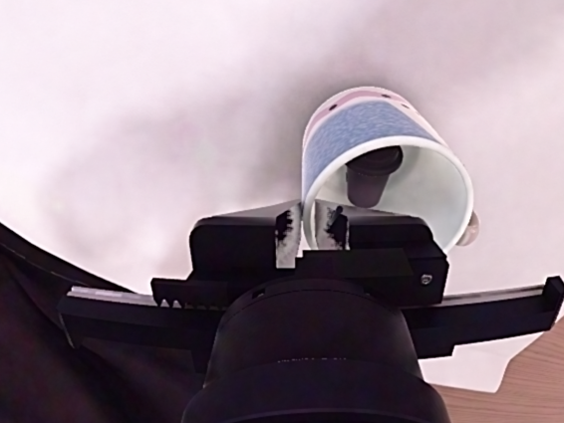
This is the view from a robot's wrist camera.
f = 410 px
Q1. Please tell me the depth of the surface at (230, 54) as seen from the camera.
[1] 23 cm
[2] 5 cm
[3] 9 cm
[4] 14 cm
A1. 1

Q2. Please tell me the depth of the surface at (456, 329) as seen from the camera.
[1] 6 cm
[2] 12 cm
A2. 2

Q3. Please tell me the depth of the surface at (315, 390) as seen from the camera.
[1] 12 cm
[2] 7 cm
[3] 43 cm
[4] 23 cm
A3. 2

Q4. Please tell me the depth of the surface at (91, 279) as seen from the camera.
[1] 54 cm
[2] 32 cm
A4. 2

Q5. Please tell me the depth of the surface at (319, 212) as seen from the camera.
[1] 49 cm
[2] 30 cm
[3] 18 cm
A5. 3

